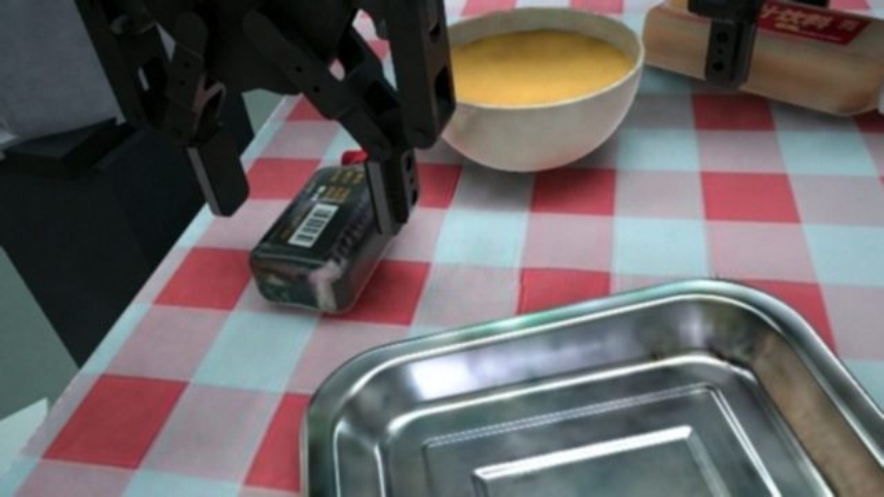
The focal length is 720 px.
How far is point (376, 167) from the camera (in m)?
0.27
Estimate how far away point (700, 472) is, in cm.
23.1
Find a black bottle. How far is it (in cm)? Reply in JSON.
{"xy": [307, 251], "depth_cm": 29.7}
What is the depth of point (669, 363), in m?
0.27
